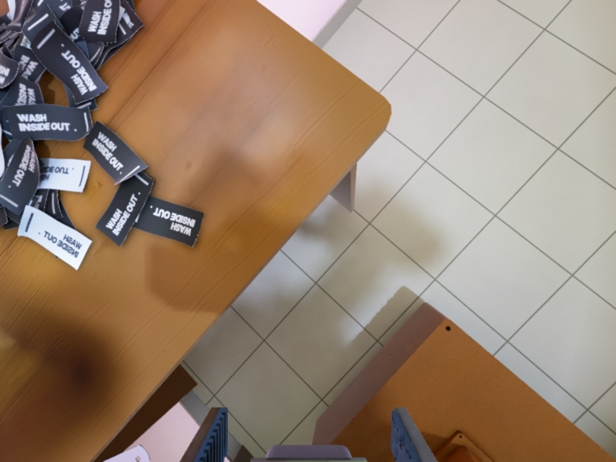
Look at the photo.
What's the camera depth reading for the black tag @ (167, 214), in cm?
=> Approximately 30.1 centimetres.
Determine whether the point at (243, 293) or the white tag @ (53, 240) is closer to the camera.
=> It's the white tag @ (53, 240).
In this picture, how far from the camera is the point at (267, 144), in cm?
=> Roughly 28.8 centimetres.
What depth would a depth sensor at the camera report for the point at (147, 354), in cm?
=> Estimated at 29.7 centimetres.
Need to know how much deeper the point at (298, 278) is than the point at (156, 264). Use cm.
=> 72.1 centimetres farther.
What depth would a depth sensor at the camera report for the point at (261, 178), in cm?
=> The depth is 28.7 centimetres.
